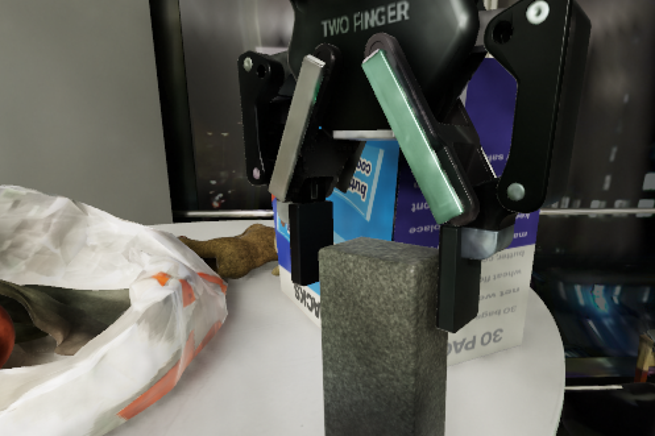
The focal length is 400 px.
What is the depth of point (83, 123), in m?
1.293
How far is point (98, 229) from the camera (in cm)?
46.2
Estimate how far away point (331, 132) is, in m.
0.157
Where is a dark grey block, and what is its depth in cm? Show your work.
Location: (372, 432)
Edge pixels: (323, 391), (446, 387)
Size in pixels = √((446 − 323)² + (391 − 387)²) = 123 px
True size ≈ 5.7 cm
Depth = focal length × true size / size in pixels = 400 × 5.7 / 123 = 18.5 cm
